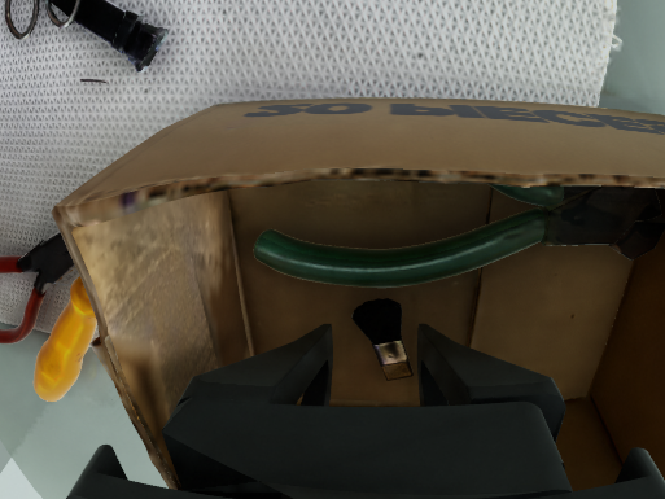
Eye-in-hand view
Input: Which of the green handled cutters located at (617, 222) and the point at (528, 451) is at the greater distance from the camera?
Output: The green handled cutters located at (617, 222) is the more distant one.
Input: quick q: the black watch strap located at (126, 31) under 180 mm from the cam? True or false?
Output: True.
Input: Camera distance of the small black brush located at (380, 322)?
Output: 170 mm from the camera.
